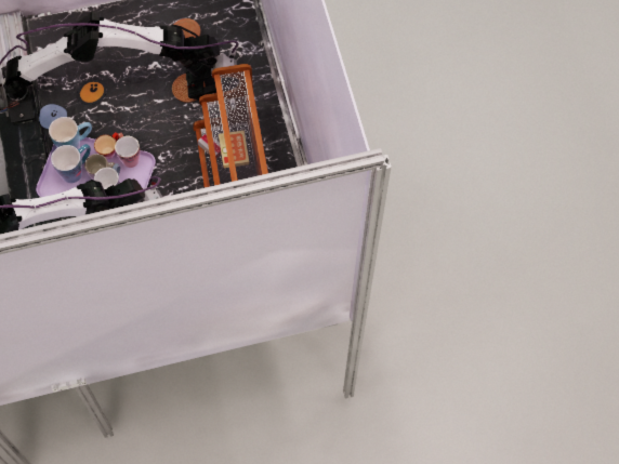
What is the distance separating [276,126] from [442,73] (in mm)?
1173

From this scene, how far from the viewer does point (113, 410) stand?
387.4 cm

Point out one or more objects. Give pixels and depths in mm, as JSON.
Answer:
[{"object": "teal blue cup", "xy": [71, 167], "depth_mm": 3378}, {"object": "wooden rack", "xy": [234, 115], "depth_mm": 3127}]

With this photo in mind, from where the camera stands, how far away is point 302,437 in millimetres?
3846

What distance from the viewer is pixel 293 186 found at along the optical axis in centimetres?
233.5

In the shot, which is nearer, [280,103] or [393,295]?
[280,103]

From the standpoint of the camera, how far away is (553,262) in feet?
13.478

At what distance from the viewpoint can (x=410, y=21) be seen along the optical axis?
4510 mm

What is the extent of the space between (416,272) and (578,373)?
2.112 feet

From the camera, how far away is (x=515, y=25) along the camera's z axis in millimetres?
4507

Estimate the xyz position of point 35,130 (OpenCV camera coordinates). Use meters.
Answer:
(-0.814, -0.302, 3.441)

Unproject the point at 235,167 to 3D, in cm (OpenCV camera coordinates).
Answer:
(-19.5, -17.1, 305.9)

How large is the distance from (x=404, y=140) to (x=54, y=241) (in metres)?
2.216

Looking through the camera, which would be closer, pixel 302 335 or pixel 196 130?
pixel 196 130

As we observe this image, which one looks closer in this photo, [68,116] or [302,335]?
[68,116]

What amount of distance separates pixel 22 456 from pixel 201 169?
1.093m

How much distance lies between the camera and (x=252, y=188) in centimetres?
230.6

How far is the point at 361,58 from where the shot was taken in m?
4.438
